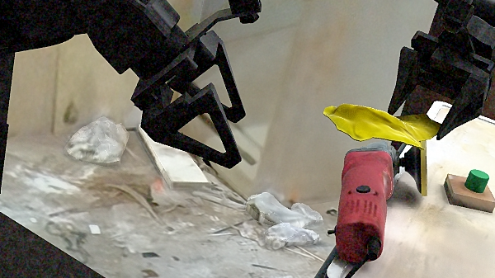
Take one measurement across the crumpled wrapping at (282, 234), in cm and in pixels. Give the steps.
True span ≈ 14.7 cm
Opposite edges: (264, 236), (315, 232)
Apparent span = √((315 - 264)² + (236 - 232)²) = 51 px
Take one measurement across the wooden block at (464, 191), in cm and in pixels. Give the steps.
True span ≈ 7.3 cm
Opposite edges: (444, 187), (494, 198)
Apparent span = √((494 - 444)² + (198 - 187)²) = 51 px
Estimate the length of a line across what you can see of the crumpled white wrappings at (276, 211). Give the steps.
True span ≈ 21.6 cm
Opposite edges: (246, 202), (315, 223)
Apparent span = √((315 - 246)² + (223 - 202)²) = 72 px
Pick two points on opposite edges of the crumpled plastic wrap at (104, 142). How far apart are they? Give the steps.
True span ≈ 15.1 cm
Opposite edges: (76, 132), (124, 150)
Apparent span = √((124 - 76)² + (150 - 132)²) = 51 px
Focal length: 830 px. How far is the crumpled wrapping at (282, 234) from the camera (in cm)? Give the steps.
Distance from the camera = focal length × true span / apparent span = 830 × 14.7 / 51 = 239.2 cm
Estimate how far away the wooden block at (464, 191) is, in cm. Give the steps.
Distance from the camera = focal length × true span / apparent span = 830 × 7.3 / 51 = 118.8 cm
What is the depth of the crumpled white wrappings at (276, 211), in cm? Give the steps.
Distance from the camera = focal length × true span / apparent span = 830 × 21.6 / 72 = 249.0 cm
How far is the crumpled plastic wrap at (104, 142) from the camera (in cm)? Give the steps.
Distance from the camera = focal length × true span / apparent span = 830 × 15.1 / 51 = 245.7 cm
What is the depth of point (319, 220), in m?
2.47
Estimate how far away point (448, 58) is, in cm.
95.6
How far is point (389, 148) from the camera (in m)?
1.15
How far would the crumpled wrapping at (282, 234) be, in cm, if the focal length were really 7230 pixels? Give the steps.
Distance from the camera = focal length × true span / apparent span = 7230 × 14.7 / 51 = 2083.9 cm
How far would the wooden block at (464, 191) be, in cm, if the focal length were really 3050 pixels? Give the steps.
Distance from the camera = focal length × true span / apparent span = 3050 × 7.3 / 51 = 436.6 cm
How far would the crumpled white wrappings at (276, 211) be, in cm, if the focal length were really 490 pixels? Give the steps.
Distance from the camera = focal length × true span / apparent span = 490 × 21.6 / 72 = 147.0 cm
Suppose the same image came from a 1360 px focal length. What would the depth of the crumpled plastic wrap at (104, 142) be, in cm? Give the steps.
Distance from the camera = focal length × true span / apparent span = 1360 × 15.1 / 51 = 402.7 cm
